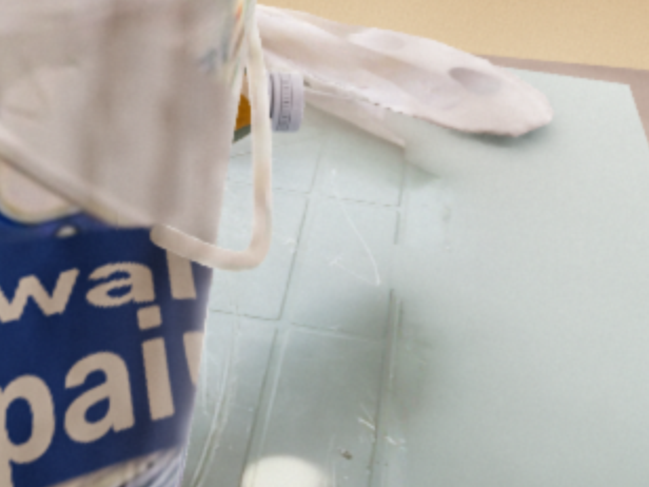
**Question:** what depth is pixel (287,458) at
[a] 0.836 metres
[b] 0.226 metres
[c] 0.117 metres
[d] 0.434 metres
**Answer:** [d] 0.434 metres

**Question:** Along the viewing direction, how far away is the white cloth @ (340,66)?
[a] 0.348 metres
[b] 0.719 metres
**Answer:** [b] 0.719 metres

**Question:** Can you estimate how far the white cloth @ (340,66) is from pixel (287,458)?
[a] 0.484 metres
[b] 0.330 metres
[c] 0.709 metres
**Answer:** [b] 0.330 metres

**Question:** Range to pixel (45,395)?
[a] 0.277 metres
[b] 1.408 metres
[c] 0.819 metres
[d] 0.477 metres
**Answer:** [a] 0.277 metres

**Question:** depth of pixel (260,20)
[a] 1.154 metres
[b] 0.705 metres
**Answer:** [b] 0.705 metres

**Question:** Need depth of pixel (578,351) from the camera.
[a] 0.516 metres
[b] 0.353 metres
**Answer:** [a] 0.516 metres

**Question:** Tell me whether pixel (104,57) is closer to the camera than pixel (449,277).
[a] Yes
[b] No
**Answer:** [a] Yes

